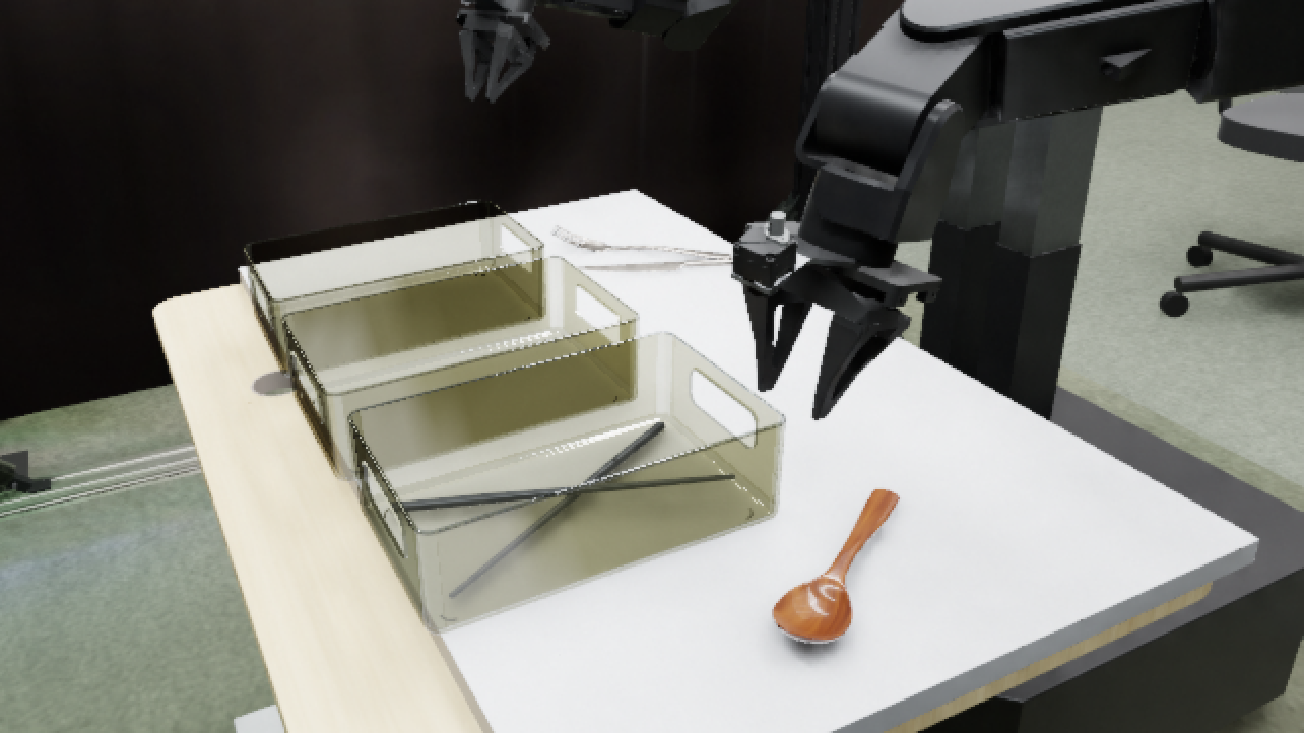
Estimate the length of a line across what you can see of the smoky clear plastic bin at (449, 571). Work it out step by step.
Physical size: about 28.0 cm
Opposite edges: (371, 529), (785, 418)
Size in pixels = sqrt((785 - 371)^2 + (529 - 418)^2) = 429 px
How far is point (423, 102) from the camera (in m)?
2.223
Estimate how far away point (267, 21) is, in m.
2.055
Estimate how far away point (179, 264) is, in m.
2.115
